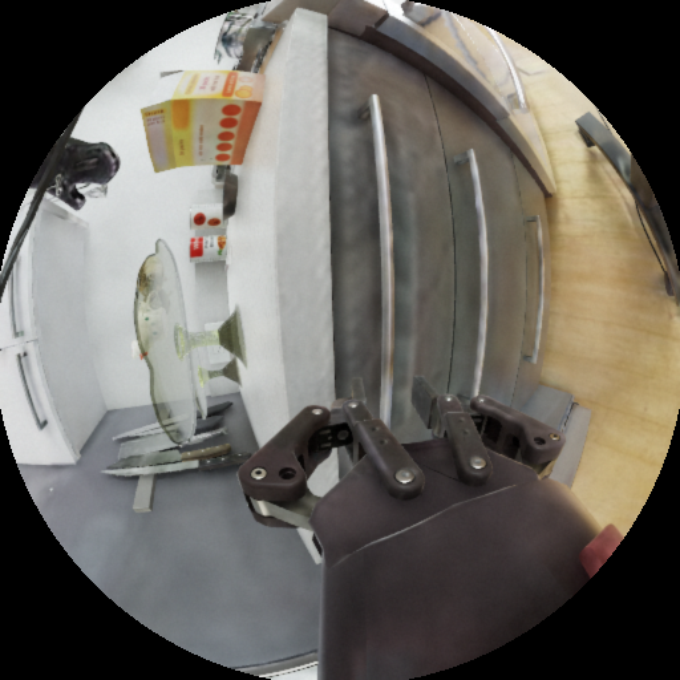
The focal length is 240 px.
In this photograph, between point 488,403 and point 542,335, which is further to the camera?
point 542,335

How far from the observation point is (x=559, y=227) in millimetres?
499

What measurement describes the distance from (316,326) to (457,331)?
19.5cm

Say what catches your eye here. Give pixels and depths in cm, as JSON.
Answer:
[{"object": "green dish", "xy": [178, 345], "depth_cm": 28.7}, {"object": "light brown panel", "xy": [545, 174], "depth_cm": 37.3}, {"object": "counter drawer", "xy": [476, 223], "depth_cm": 26.1}, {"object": "cardboard box", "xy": [189, 118], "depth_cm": 14.7}]

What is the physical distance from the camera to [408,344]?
228 millimetres

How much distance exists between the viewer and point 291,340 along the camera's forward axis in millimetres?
149

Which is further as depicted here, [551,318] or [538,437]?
[551,318]

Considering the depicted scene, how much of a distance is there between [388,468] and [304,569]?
11.43 inches

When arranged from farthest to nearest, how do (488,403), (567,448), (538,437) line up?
(567,448)
(488,403)
(538,437)

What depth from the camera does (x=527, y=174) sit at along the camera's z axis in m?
0.383

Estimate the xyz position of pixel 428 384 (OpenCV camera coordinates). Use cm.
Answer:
(5.7, 2.9, 14.4)

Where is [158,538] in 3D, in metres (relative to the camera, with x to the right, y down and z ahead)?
(-0.273, 0.299, 0.193)

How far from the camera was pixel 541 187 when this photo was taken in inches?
17.97

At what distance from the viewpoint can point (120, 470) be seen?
0.283 meters

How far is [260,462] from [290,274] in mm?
107

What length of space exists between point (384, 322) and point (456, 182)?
8.90 inches

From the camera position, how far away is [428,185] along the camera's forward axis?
0.683 feet

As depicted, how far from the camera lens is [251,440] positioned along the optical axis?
489 millimetres
